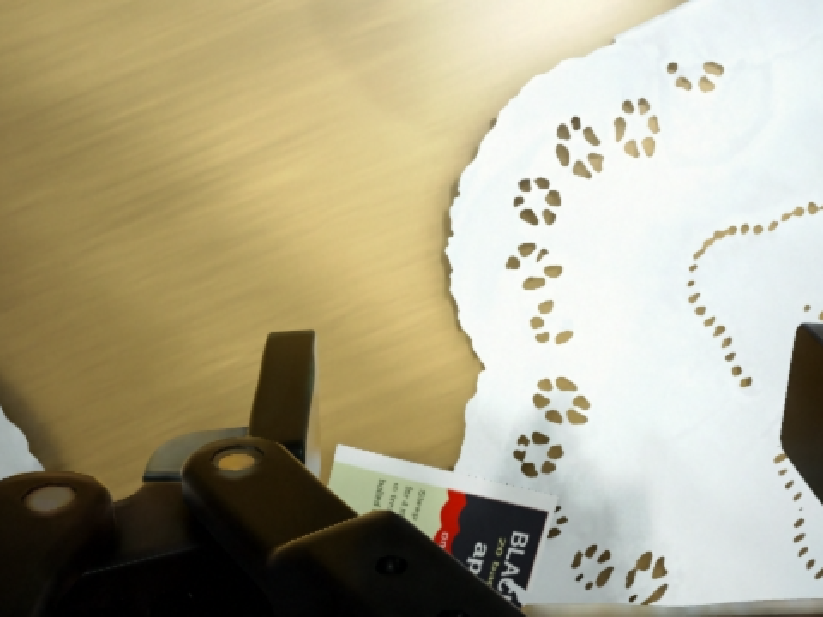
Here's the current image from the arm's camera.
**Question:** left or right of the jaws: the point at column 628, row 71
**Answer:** right

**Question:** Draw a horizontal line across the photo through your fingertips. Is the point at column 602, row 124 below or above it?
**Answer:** above

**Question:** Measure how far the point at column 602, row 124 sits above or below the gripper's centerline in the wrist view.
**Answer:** up: 1.5cm

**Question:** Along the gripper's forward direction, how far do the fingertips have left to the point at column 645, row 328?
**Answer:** approx. 9.5cm

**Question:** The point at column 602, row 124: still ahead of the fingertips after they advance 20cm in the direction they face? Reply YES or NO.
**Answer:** NO

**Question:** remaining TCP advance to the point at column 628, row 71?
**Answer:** approx. 11.1cm

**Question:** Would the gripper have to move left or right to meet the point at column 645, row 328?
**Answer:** right

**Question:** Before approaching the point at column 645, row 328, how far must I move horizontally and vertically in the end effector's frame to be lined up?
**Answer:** right: 4.3cm and down: 3.4cm

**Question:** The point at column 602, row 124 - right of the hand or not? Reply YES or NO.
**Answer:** YES

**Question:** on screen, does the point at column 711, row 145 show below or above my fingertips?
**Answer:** above

